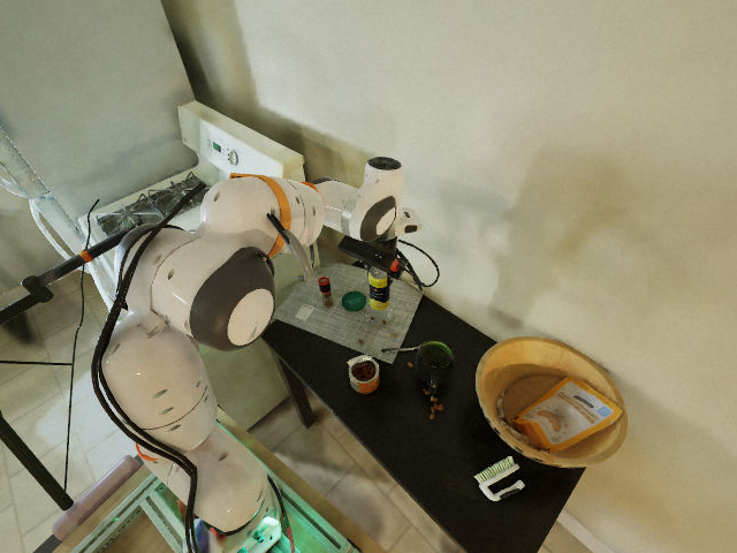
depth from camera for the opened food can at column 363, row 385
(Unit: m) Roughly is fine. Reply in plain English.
Maybe 1.00 metres.

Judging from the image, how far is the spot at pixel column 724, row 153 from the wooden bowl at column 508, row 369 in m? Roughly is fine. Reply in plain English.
Roughly 0.62 metres in a straight line.

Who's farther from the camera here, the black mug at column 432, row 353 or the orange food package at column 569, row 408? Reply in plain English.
The more distant is the black mug.

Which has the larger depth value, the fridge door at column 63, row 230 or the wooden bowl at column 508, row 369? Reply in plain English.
The farther one is the fridge door.

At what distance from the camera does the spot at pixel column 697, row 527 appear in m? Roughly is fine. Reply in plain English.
Its depth is about 0.99 metres.

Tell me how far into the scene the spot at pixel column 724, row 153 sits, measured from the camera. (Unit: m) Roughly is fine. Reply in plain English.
It's 0.57 metres away.

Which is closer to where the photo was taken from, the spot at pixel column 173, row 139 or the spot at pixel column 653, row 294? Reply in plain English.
The spot at pixel column 653, row 294.

